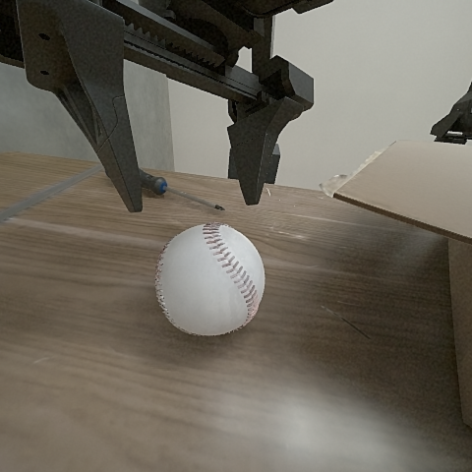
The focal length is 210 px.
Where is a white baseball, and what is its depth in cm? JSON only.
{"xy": [224, 274], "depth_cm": 11.1}
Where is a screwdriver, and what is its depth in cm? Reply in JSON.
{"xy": [161, 186], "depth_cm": 31.0}
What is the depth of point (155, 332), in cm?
15.0
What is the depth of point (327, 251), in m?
0.240
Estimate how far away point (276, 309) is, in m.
0.172
